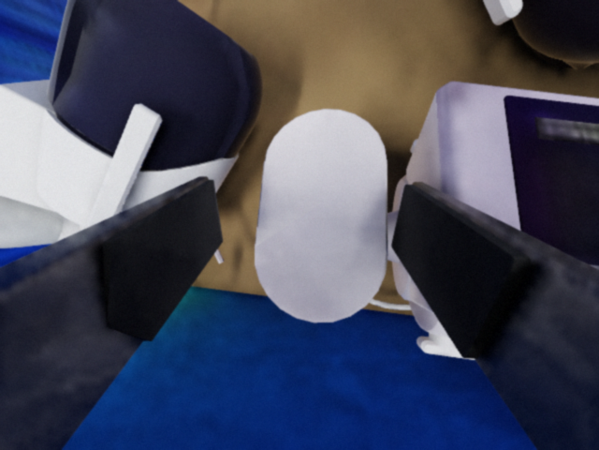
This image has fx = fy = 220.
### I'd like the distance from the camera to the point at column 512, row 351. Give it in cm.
The camera is 4.3 centimetres from the point at column 512, row 351.

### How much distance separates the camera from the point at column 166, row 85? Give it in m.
0.133 metres or so.

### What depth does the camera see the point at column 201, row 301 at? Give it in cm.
About 29.3 centimetres from the camera.

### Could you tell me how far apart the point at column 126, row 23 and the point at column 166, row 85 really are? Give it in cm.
approx 3.2 centimetres

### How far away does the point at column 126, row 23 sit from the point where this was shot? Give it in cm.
It's roughly 12.0 centimetres from the lens.

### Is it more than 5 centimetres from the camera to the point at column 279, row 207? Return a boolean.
true

